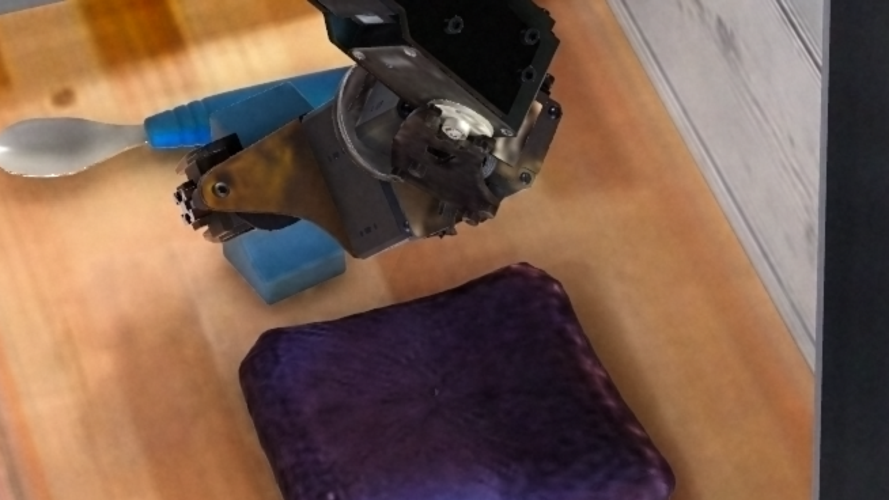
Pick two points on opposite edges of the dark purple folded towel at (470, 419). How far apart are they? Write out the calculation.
Real size ~ 10.7 cm
Edge pixels: (272, 473), (613, 381)
Size in the image = sqrt((613 - 272)**2 + (473 - 381)**2) = 353 px
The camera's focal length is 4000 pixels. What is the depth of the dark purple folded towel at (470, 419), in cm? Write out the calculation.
Depth = focal length * real size / size in the image = 4000 * 10.7 / 353 = 121.2 cm
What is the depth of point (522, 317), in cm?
122.9
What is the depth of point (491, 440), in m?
1.19
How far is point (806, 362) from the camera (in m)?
1.24
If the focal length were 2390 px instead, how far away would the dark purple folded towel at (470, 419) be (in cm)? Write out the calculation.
Depth = focal length * real size / size in the image = 2390 * 10.7 / 353 = 72.4 cm
